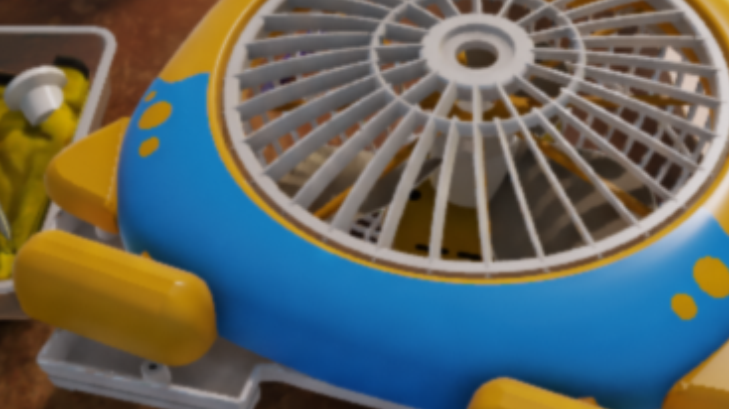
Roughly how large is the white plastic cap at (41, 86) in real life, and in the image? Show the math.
Physical size ≈ 2.7 cm
Edges: (20, 111), (57, 68)
Apparent size = √((57 − 20)² + (111 − 68)²) = 57 px
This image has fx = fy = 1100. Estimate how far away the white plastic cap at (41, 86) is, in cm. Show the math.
Distance = focal length × physical size / apparent size = 1100 × 2.7 / 57 = 52.1 cm
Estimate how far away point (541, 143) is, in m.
0.401
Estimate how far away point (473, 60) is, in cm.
46.8
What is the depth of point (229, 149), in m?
0.388
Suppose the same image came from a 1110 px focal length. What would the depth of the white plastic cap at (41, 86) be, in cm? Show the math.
Distance = focal length × physical size / apparent size = 1110 × 2.7 / 57 = 52.6 cm
